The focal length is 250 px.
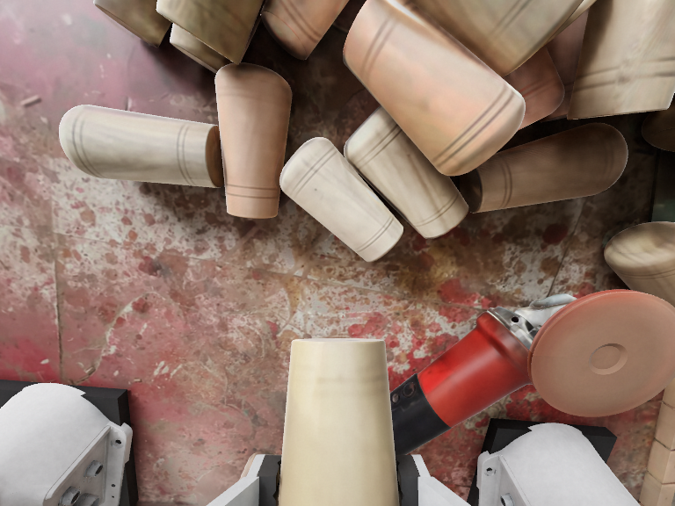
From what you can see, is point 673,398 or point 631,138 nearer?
point 631,138

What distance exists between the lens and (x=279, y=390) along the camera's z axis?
35.2 centimetres

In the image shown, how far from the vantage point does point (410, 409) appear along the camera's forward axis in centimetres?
29.7

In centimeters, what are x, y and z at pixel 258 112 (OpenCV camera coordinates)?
(-6.7, -12.0, 21.6)

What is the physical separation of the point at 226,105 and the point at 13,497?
1.426 ft

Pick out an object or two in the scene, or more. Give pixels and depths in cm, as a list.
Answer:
- wooden leg [264, 126]: 22.2 cm
- angle grinder [584, 336]: 21.7 cm

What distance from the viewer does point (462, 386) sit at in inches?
10.91

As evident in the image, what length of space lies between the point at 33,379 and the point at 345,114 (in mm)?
535

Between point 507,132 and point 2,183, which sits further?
point 2,183

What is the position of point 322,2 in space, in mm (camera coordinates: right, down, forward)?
(-13, -207, 210)

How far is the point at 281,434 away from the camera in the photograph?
0.369 meters

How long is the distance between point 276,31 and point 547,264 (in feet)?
1.277

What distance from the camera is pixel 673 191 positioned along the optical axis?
29.0cm

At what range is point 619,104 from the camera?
180 mm

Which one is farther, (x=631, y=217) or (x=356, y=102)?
(x=631, y=217)

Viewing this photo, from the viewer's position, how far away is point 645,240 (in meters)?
0.266

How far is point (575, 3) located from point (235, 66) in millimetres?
221

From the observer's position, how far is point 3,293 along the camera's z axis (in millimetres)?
317
